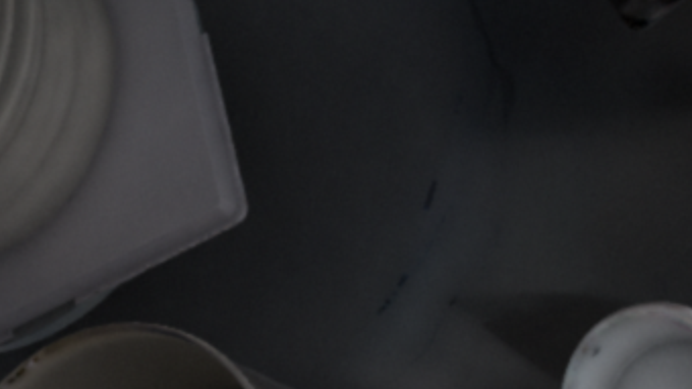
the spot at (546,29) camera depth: 1.5m.
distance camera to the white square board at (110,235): 1.5m.
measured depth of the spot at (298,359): 1.6m.
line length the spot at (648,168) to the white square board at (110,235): 0.3m.
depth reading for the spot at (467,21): 1.6m.
